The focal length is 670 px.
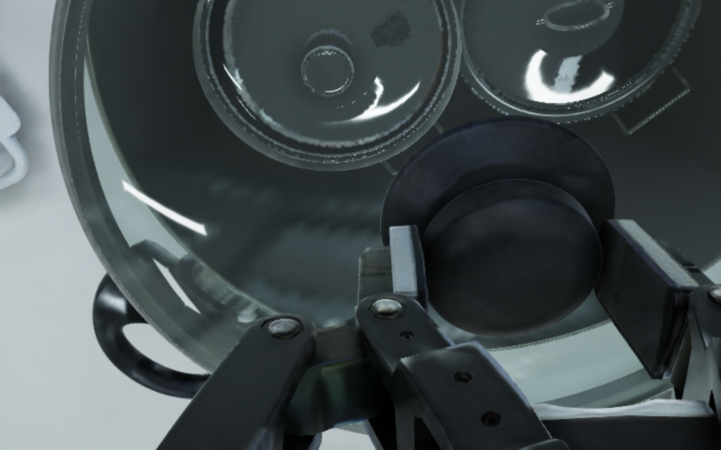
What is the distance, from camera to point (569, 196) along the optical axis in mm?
157

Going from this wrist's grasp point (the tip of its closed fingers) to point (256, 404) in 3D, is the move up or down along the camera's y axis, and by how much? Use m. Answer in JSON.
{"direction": "down", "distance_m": 0.019}

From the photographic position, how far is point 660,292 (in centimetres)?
13.3

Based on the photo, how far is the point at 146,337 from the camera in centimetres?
44.1

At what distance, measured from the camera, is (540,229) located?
0.151 m

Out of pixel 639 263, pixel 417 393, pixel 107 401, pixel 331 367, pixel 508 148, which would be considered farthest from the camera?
pixel 107 401

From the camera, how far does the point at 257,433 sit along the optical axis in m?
0.093

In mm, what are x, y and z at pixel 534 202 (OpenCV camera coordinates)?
(39, -5, 150)

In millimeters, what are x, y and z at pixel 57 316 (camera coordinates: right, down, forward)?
(-194, 59, 429)

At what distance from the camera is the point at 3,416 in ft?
1.624

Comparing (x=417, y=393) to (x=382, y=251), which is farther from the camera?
(x=382, y=251)

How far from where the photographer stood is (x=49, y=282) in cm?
41.1

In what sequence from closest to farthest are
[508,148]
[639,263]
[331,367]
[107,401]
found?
1. [331,367]
2. [639,263]
3. [508,148]
4. [107,401]

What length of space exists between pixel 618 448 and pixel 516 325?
7.7 cm

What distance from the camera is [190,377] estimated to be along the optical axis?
301 millimetres

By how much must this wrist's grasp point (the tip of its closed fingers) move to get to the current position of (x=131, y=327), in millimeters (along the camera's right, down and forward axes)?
(-185, 59, 266)

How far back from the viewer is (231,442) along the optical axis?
9.1 cm

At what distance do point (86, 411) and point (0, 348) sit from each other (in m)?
0.079

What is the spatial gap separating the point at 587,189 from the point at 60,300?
35.5cm

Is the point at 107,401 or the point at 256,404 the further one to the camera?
the point at 107,401

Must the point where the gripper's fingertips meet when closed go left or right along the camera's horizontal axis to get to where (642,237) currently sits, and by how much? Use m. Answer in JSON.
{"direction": "right", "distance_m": 0.026}

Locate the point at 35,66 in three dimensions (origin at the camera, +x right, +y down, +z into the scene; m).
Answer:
(-0.156, -0.077, 0.323)

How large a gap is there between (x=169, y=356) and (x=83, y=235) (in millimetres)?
110

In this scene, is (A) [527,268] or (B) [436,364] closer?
(B) [436,364]

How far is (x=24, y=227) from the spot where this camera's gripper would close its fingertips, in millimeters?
314

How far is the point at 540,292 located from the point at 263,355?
77mm
